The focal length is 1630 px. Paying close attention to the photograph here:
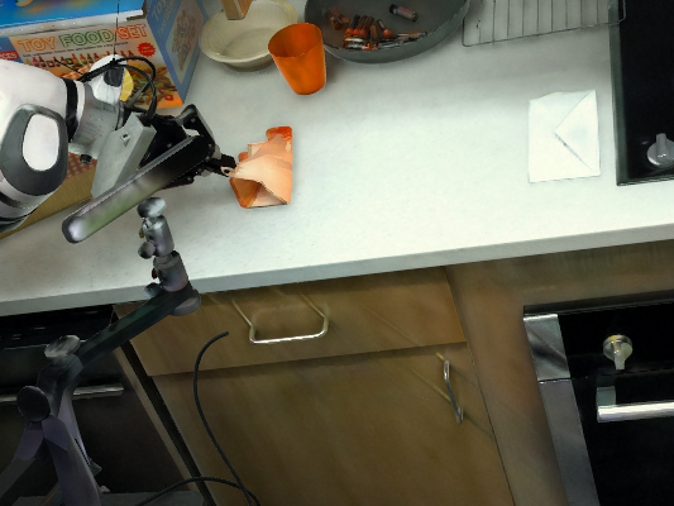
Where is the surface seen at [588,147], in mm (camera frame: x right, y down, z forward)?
(323, -136, 2085)

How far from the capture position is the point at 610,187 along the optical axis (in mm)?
2031

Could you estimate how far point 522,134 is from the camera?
214.2 centimetres

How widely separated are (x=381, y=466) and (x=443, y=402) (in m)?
0.18

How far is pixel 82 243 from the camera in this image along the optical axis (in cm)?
221.2

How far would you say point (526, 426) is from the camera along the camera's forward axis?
7.544 feet

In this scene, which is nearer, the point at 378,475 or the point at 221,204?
the point at 221,204

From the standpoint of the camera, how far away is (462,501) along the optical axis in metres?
2.43

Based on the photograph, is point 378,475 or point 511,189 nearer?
point 511,189

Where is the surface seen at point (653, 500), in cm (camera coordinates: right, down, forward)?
(45.9, 35.9, 235.5)

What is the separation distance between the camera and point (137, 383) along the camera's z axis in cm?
225.5

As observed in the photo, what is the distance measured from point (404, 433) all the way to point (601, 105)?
21.65 inches

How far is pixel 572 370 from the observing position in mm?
2164

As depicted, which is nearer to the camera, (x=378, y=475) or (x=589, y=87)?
(x=589, y=87)

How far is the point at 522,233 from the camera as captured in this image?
2013mm

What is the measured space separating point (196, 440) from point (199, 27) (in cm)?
62.0

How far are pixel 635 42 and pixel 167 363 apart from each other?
77.8 cm
